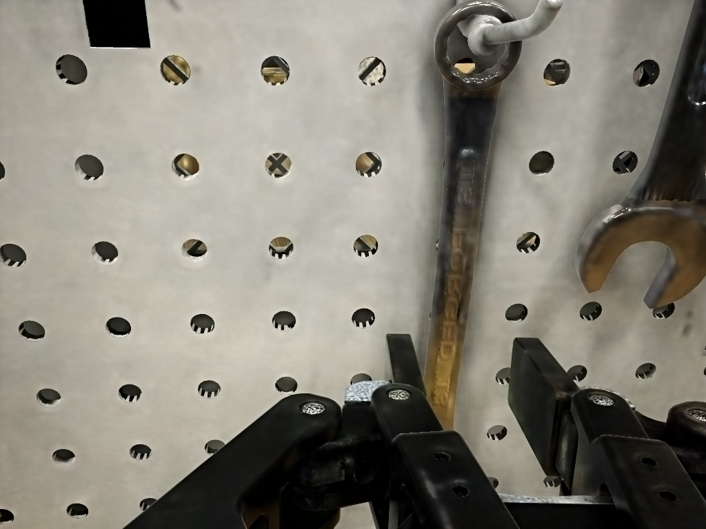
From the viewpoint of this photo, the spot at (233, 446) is 4.1in away.
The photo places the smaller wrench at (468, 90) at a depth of 5.8in.
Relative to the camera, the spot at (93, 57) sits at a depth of 5.7in.
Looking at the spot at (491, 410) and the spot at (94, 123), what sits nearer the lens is the spot at (94, 123).
